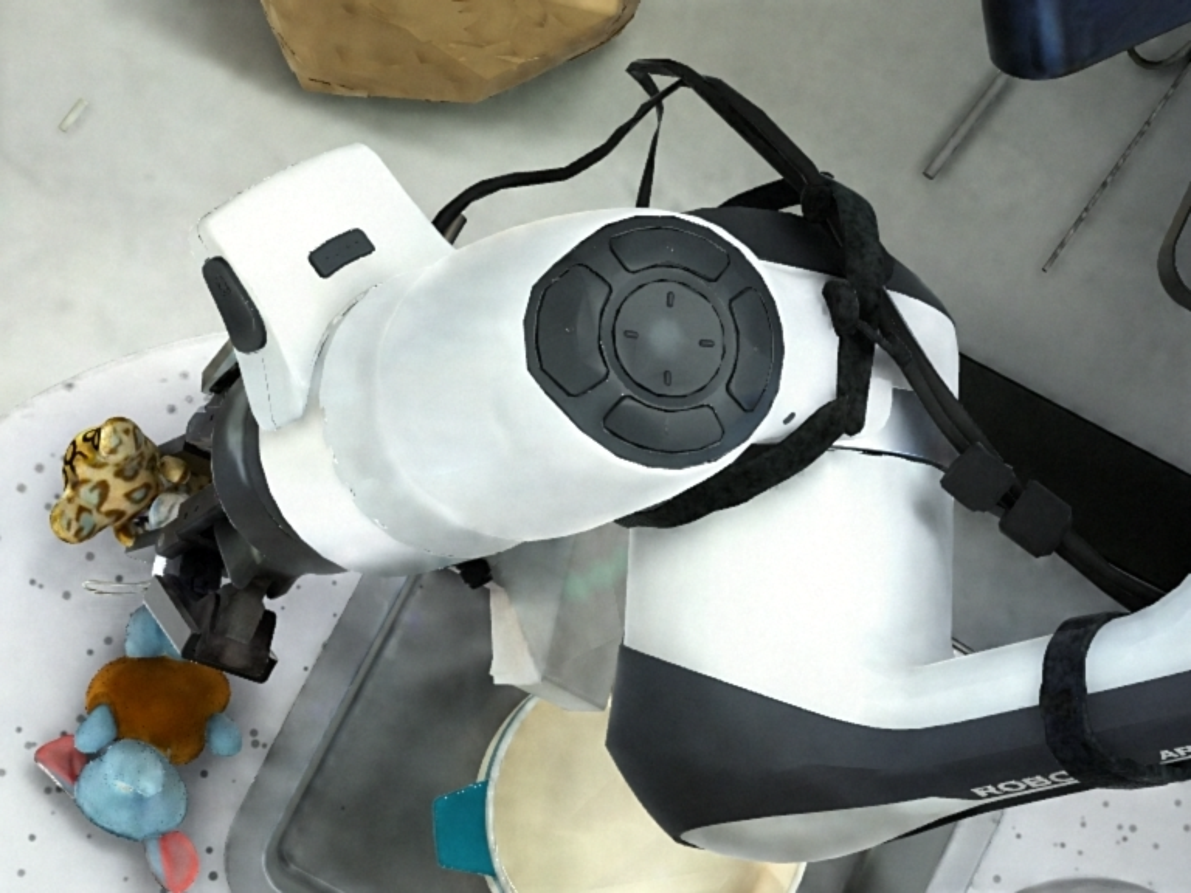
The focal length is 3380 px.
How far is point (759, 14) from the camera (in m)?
1.885
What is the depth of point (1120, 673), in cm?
88.6
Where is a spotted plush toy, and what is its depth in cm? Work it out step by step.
Position in the image: (121, 487)
Edges: (82, 542), (154, 444)
Span in pixels = sqrt((154 - 82)^2 + (542 - 444)^2) = 122 px
Real span ≈ 4.2 cm
Depth = focal length * real span / span in pixels = 3380 * 4.2 / 122 = 116.4 cm
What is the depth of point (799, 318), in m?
0.926
